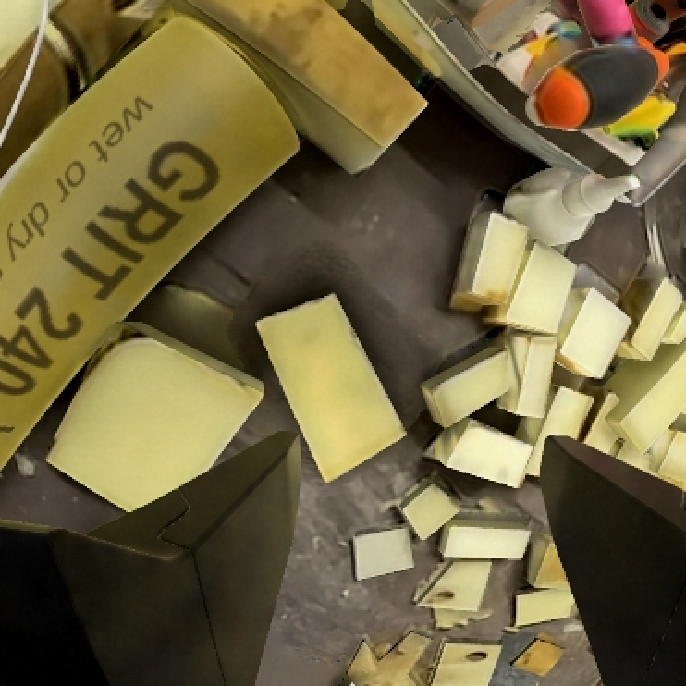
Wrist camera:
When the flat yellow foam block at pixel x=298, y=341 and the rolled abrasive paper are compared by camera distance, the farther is the flat yellow foam block.
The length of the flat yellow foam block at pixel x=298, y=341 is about 6.6 centimetres.
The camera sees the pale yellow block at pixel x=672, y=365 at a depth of 22.7 centimetres.
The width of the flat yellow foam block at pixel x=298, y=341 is 3.5 centimetres.
